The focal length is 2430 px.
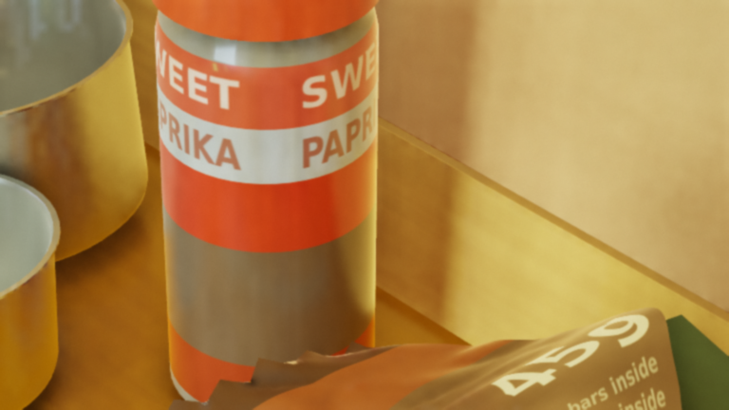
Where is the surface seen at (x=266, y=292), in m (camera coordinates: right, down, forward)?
(-0.021, 0.018, 0.508)

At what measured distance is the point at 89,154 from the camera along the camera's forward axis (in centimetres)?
56.3

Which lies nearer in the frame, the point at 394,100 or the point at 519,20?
the point at 519,20

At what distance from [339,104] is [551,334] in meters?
0.08

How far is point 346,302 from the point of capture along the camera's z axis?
0.52 m

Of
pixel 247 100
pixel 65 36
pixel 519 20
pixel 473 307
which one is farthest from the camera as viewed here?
pixel 65 36

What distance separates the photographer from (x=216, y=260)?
0.51m

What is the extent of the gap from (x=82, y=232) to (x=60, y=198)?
0.039ft

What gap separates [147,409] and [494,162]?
0.309 feet

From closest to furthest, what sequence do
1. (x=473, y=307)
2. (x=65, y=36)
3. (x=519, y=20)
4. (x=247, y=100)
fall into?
(x=247, y=100), (x=519, y=20), (x=473, y=307), (x=65, y=36)

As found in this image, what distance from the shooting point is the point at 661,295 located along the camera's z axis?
50.5 centimetres

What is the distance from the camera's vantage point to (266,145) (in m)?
0.49

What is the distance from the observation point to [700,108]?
484 millimetres

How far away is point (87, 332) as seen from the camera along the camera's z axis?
56.2cm

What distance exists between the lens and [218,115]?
1.592ft

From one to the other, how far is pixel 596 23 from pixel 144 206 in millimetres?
153

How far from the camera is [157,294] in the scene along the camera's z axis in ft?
1.88

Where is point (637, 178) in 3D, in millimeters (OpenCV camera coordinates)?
(57, -5, 503)

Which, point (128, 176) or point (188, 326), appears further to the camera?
point (128, 176)

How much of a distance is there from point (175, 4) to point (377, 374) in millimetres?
101

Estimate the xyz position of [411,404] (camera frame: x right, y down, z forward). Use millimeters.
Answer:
(8, 33, 404)

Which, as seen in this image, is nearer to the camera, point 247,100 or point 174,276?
point 247,100

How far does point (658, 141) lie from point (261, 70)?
8.3 centimetres
